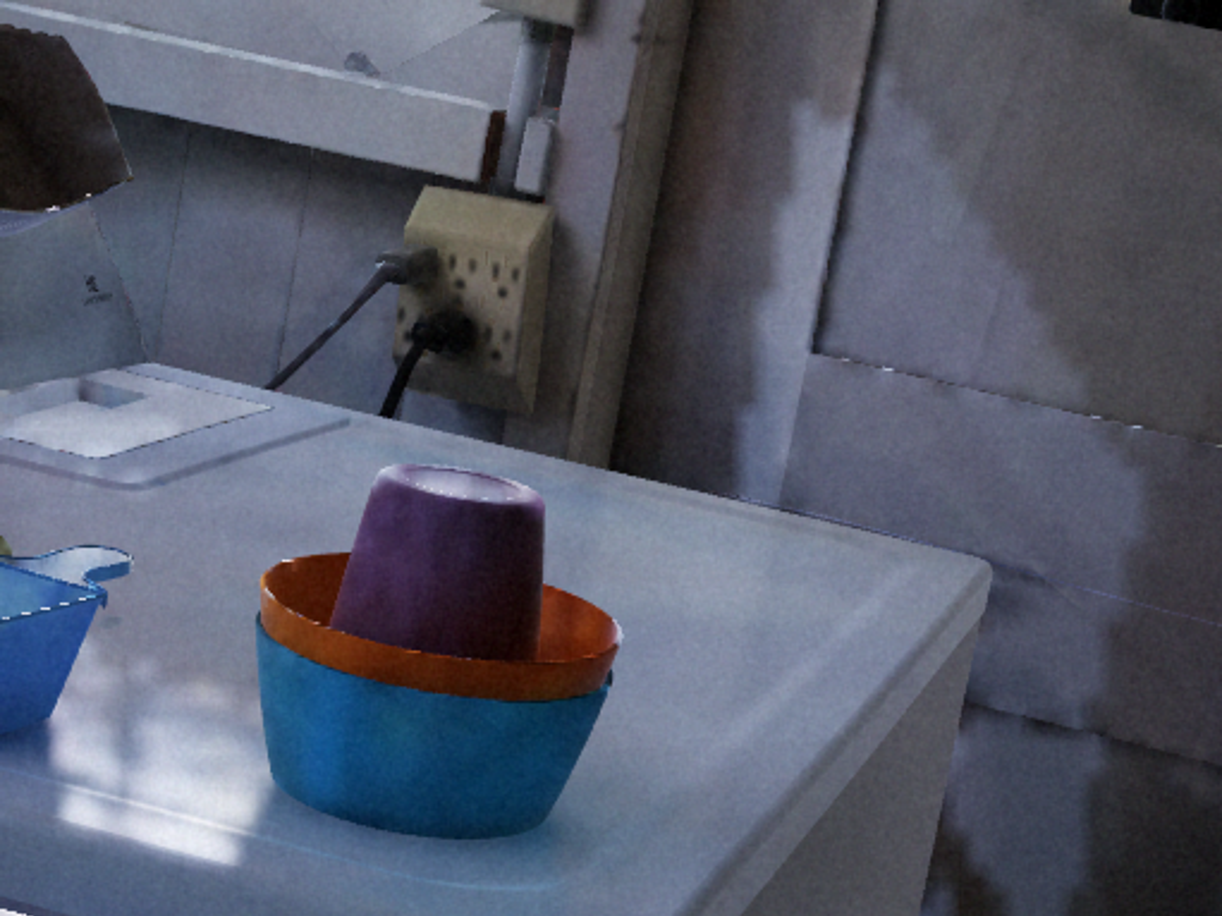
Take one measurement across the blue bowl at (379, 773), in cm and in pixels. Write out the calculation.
Physical span ~ 10.1 cm
Edges: (260, 710), (576, 762)
Span in the image = sqrt((576 - 260)**2 + (762 - 710)**2) = 320 px
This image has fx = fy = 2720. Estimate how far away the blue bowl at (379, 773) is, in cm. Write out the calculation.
Depth = focal length * physical span / span in the image = 2720 * 10.1 / 320 = 85.8 cm
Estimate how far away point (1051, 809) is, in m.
1.704
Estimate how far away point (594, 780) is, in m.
0.949
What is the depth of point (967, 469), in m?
1.680
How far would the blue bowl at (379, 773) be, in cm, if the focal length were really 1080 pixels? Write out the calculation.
Depth = focal length * physical span / span in the image = 1080 * 10.1 / 320 = 34.1 cm
